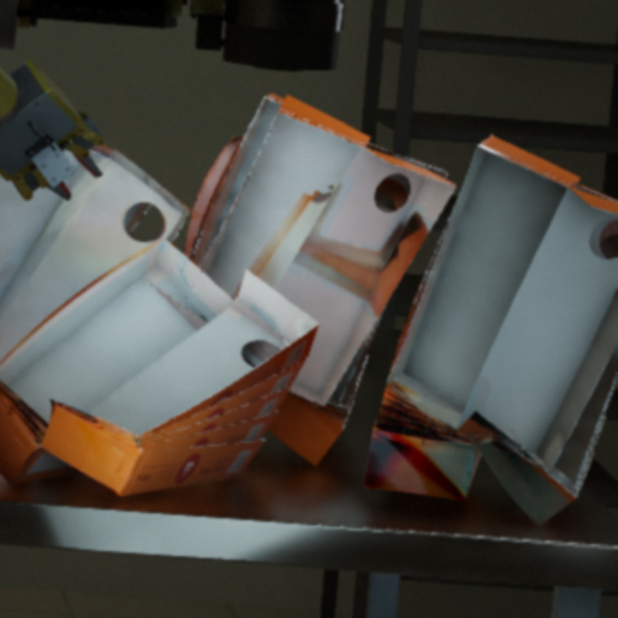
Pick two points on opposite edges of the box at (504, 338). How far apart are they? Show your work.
Actual size ≈ 25.3 cm
Edge pixels: (462, 432), (578, 176)
Size in pixels = √((578 − 462)² + (432 − 176)²) = 281 px
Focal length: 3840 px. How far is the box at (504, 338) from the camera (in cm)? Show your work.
Distance = focal length × actual size ÷ size in pixels = 3840 × 25.3 ÷ 281 = 345.7 cm
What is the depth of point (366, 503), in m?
3.537
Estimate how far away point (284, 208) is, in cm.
373.3
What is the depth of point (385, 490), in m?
3.637
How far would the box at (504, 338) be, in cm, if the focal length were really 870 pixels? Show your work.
Distance = focal length × actual size ÷ size in pixels = 870 × 25.3 ÷ 281 = 78.3 cm
